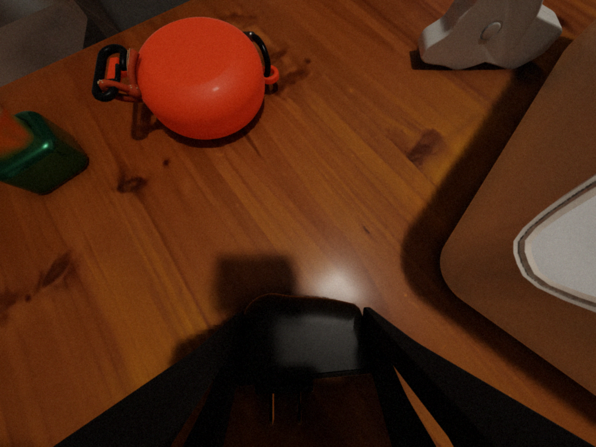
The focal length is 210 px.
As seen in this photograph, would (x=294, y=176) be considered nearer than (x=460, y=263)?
No

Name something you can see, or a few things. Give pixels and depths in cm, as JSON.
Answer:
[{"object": "black wall charger", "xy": [318, 332], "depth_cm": 9.6}, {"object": "orange round case", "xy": [183, 72], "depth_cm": 11.9}, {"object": "green jar", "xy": [25, 155], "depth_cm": 12.3}]

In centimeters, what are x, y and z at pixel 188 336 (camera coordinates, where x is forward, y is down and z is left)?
(11.7, 6.3, 6.0)

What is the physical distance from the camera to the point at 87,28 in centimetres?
48.1

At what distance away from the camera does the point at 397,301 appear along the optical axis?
12.1 centimetres

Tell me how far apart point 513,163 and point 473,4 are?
10.4 centimetres

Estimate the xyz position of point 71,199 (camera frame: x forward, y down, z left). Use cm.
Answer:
(14.1, -1.6, 15.0)

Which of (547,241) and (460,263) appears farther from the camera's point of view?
(547,241)

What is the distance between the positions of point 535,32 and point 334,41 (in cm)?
13.6

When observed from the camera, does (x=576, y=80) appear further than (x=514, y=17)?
No

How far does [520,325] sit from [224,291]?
5.63 inches

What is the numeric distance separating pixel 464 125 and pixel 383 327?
0.159 meters

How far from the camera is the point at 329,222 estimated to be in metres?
0.135

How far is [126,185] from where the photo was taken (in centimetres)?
14.4

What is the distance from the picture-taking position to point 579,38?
0.147 metres

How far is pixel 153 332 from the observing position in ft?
0.387

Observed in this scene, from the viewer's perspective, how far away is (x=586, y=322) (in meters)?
0.063

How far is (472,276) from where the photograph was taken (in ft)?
0.311
